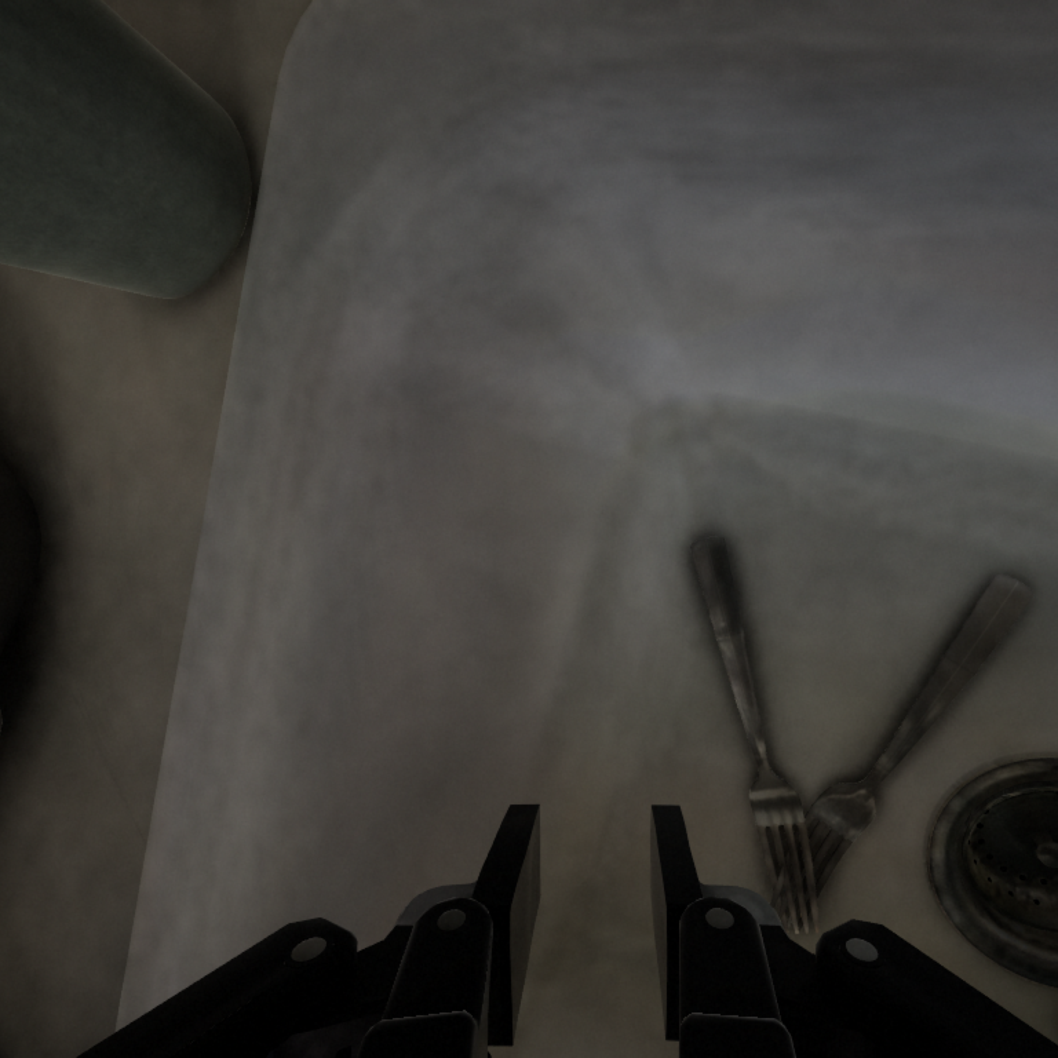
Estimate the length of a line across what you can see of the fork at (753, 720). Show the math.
Real size: about 20.3 cm
Opposite edges: (707, 537), (808, 931)
Apparent size = sqrt((808 - 707)^2 + (931 - 537)^2) = 407 px
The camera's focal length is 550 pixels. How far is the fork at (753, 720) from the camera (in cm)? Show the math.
Depth = focal length * real size / apparent size = 550 * 20.3 / 407 = 27.4 cm
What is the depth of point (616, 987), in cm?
31.4
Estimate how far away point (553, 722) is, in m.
0.29
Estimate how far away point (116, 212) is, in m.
0.12
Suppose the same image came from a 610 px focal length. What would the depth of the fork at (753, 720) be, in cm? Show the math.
Depth = focal length * real size / apparent size = 610 * 20.3 / 407 = 30.4 cm
